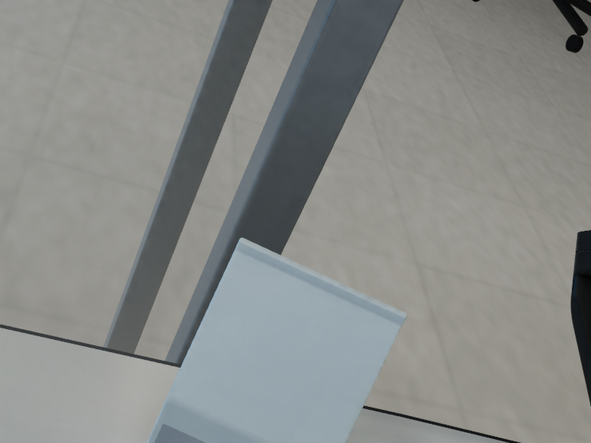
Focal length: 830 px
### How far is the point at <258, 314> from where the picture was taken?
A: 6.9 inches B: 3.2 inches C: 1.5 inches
A

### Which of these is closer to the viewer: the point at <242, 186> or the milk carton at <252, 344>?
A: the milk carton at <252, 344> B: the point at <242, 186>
A

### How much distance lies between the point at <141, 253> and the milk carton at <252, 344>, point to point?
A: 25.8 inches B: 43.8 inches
A

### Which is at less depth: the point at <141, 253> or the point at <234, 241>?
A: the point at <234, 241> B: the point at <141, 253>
A

